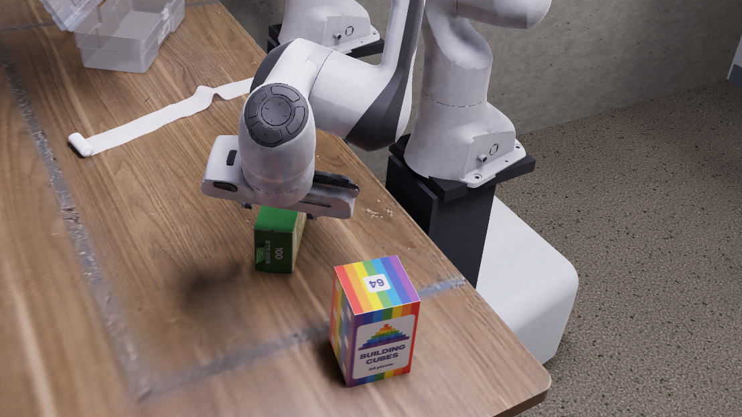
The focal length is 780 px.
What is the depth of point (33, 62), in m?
1.536
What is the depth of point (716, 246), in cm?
265.9
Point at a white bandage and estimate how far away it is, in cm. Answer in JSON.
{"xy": [97, 144], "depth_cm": 132.9}
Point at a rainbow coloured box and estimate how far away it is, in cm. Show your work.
Location: (361, 288)
Edges: (363, 261), (386, 378)
Apparent span = √((386 - 363)² + (378 - 261)²) = 119 px
Real span ≈ 14.9 cm
Depth = focal length × real span / apparent span = 780 × 14.9 / 119 = 97.7 cm
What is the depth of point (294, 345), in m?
1.009
